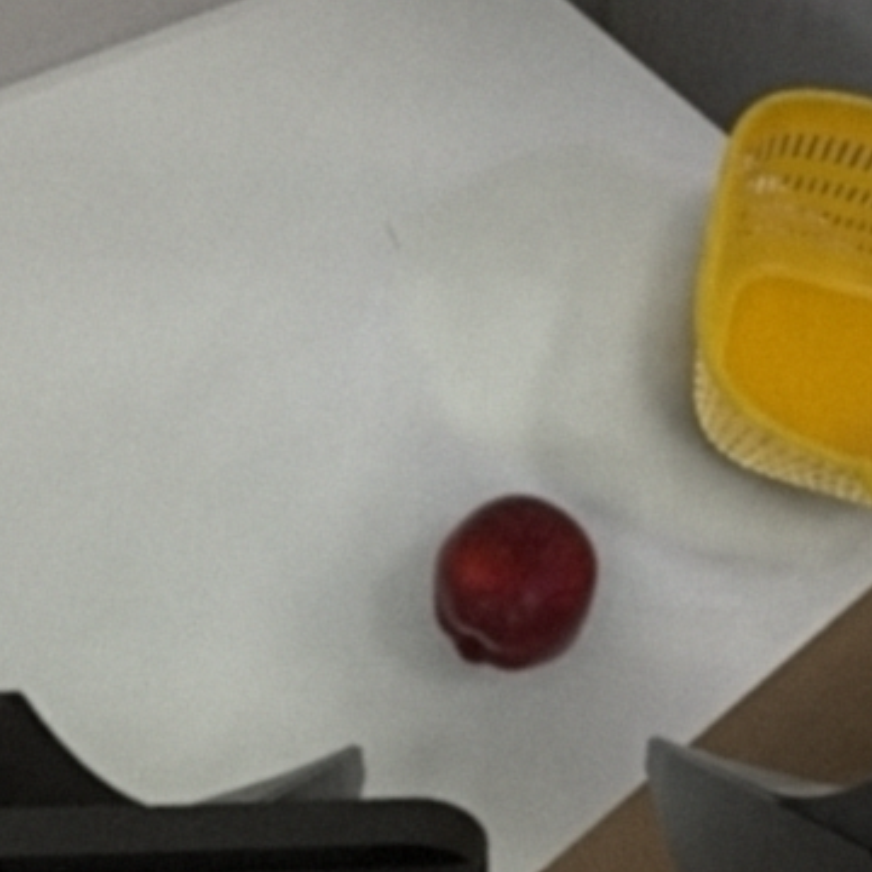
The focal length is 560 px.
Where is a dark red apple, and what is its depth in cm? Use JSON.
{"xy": [517, 575], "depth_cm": 20.4}
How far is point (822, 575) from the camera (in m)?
0.275
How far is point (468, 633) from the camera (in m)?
0.210
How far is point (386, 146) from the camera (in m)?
0.385
